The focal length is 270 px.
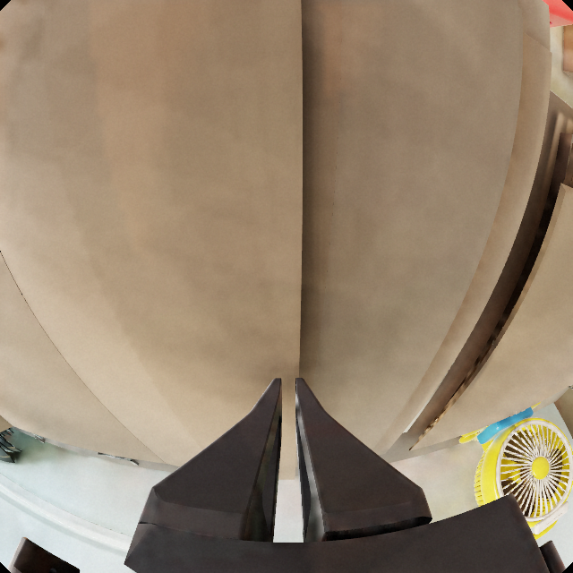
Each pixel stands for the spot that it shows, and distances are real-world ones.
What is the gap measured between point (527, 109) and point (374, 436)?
0.260 metres

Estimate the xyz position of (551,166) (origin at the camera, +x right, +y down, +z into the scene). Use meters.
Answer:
(0.185, -0.084, 0.114)

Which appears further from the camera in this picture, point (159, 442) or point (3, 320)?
point (159, 442)

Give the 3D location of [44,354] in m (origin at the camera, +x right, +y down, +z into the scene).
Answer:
(-0.156, 0.044, 0.124)

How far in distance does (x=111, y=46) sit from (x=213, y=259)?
2.74 inches

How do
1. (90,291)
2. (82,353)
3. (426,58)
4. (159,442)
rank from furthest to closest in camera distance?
(159,442) → (82,353) → (90,291) → (426,58)

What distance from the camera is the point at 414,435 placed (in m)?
0.348

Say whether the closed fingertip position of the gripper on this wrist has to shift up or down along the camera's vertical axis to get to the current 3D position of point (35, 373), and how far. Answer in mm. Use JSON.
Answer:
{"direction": "down", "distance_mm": 23}

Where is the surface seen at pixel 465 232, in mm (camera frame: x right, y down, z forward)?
(75, -23, 97)

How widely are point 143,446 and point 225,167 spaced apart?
0.267 m

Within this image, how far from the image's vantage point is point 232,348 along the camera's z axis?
103mm

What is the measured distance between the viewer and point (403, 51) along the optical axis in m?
0.057

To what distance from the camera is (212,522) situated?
3.1 cm

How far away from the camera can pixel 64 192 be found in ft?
0.206

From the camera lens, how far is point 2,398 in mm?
173

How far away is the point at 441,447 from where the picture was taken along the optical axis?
431 millimetres

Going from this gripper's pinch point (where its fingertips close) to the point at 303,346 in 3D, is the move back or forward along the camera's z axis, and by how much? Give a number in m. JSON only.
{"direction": "forward", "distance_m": 0.020}

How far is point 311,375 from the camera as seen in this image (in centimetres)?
14.5

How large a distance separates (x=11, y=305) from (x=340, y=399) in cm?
21.2

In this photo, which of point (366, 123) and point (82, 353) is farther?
point (82, 353)

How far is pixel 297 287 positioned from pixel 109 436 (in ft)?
0.836

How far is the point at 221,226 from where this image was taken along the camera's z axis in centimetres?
7.3

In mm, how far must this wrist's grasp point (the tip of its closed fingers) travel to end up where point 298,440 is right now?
25

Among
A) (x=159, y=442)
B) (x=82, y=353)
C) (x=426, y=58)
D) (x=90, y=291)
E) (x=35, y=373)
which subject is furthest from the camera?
(x=159, y=442)

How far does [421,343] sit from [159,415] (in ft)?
0.539

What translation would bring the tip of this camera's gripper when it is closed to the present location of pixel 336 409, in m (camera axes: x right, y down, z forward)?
(0.033, 0.041, 0.063)

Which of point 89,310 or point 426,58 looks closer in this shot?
point 426,58
